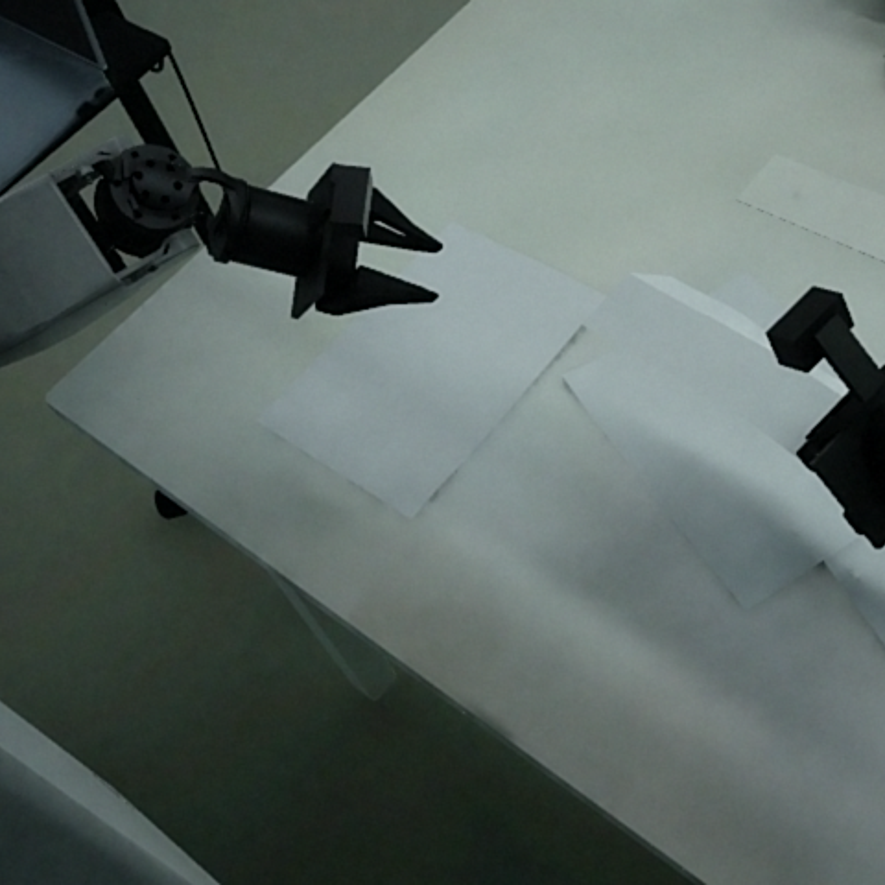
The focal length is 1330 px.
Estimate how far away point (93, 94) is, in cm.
138.9
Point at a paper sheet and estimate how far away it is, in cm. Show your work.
Location: (469, 356)
Endpoints: (333, 469), (526, 256)
Apparent size = sqrt((526 - 333)**2 + (469 - 256)**2) = 287 px
Real size ~ 29.5 cm
Distance = focal length * real size / apparent size = 1330 * 29.5 / 287 = 136.7 cm
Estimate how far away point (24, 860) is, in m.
0.446
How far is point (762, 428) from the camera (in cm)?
87.5
